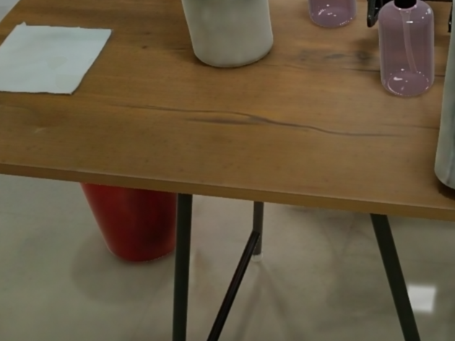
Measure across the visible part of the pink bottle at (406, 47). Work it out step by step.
Real size ≈ 6.3 cm
Opposite edges: (379, 47), (434, 47)
Size in pixels = 434 - 379 = 55 px
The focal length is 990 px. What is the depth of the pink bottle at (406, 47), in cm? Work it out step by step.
Distance from the camera = focal length · real size / size in pixels = 990 · 6.3 / 55 = 113.4 cm
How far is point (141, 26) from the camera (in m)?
1.370
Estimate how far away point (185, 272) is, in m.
1.345
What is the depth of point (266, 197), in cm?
108.3
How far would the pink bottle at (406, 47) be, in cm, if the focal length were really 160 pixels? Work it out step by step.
Distance from the camera = focal length · real size / size in pixels = 160 · 6.3 / 55 = 18.3 cm
